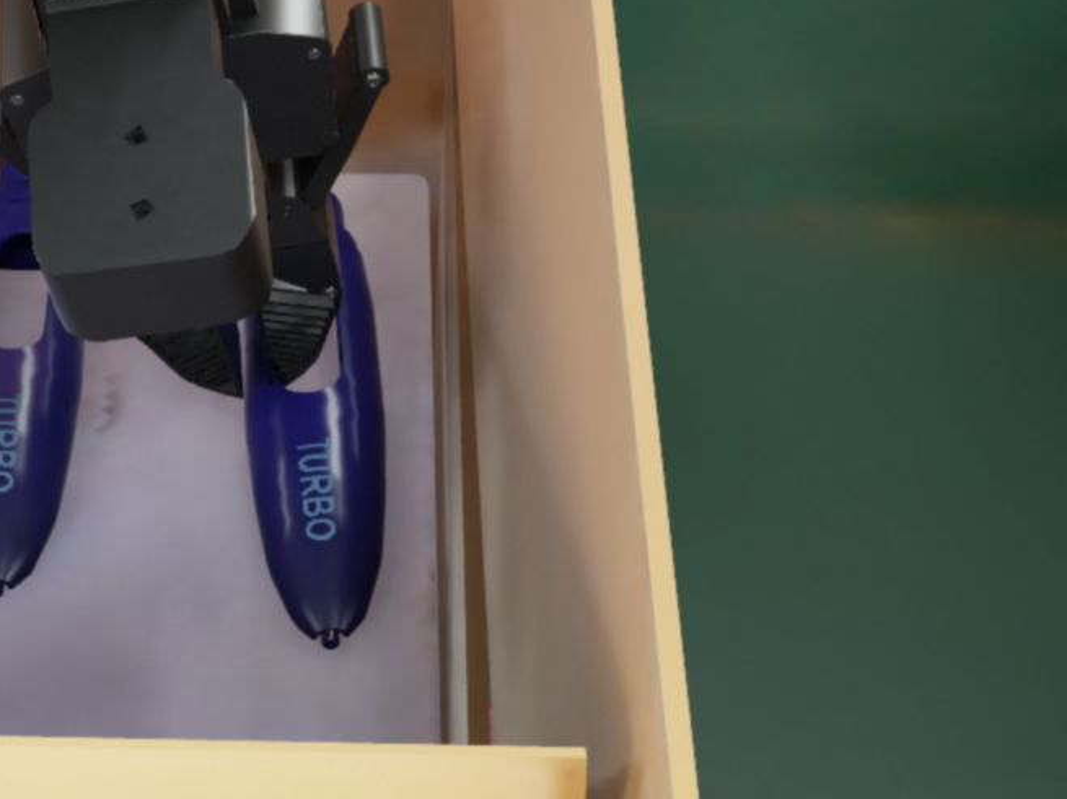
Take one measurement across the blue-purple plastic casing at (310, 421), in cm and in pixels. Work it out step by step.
Physical size ≈ 3.8 cm
Edge pixels: (244, 428), (384, 414)
Size in the image = √((384 - 244)² + (428 - 414)²) = 141 px
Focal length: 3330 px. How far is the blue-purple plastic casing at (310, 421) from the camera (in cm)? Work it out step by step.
Distance = focal length · physical size / size in the image = 3330 · 3.8 / 141 = 89.7 cm
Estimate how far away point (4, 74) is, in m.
0.80
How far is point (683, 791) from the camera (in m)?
0.51
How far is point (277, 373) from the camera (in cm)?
91.2
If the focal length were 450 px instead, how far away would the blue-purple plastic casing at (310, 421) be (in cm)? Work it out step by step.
Distance = focal length · physical size / size in the image = 450 · 3.8 / 141 = 12.1 cm
